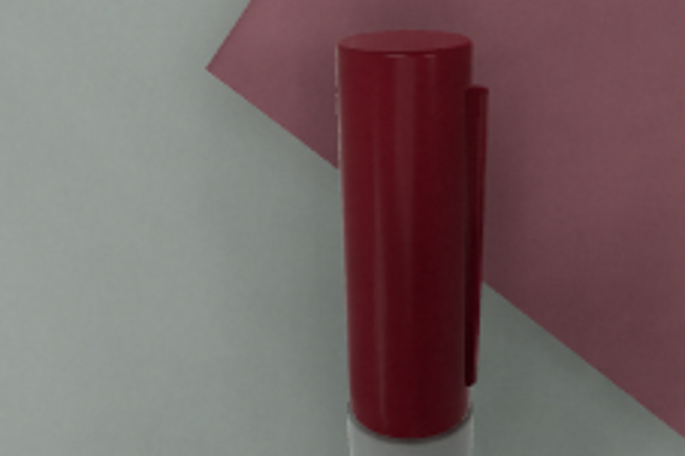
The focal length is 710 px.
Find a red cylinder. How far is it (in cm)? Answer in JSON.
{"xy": [402, 221], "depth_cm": 7.1}
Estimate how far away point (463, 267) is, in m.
0.077
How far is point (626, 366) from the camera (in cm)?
11.2
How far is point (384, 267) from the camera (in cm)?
7.4
